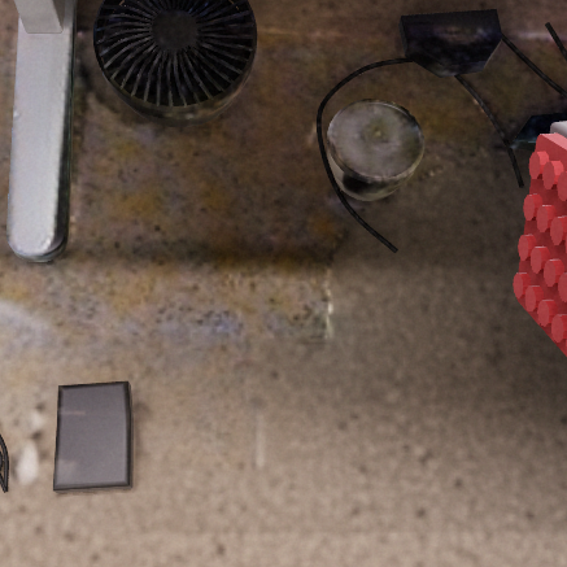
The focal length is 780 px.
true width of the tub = 0.12 m.
